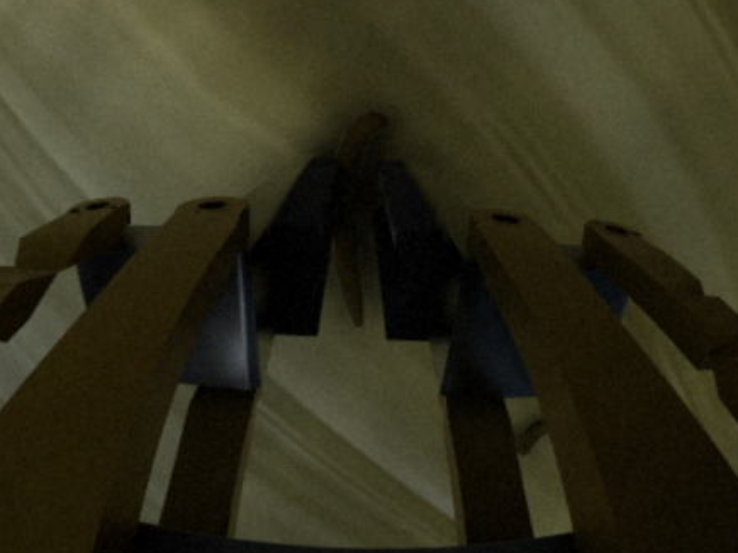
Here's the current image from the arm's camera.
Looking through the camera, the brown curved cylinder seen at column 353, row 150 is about 123 mm away.
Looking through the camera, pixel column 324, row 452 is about 166 mm away.
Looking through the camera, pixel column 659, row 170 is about 137 mm away.
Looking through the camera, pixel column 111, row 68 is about 121 mm away.
